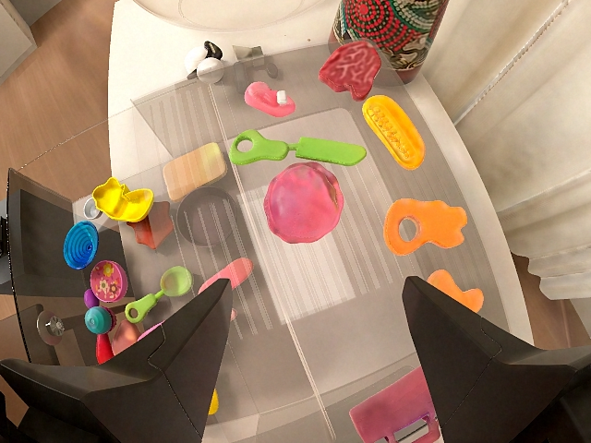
Please find the distance between the yellow orange toy corn at x=393, y=132 and the gripper's fingertips.
[1] 27.8 cm [2] 15.6 cm [3] 88.9 cm [4] 49.8 cm
Answer: 2
how far sideways is the yellow mold at x=107, y=193 from the tool tip
[1] left 23.8 cm [2] right 23.8 cm
Answer: 1
Left or right of the claw is the pink rounded toy at x=261, y=95?
[1] right [2] left
Answer: 2
Point the gripper at the red marbled toy at x=363, y=64: going by the camera picture, up or down?
[1] up [2] down
Answer: 1
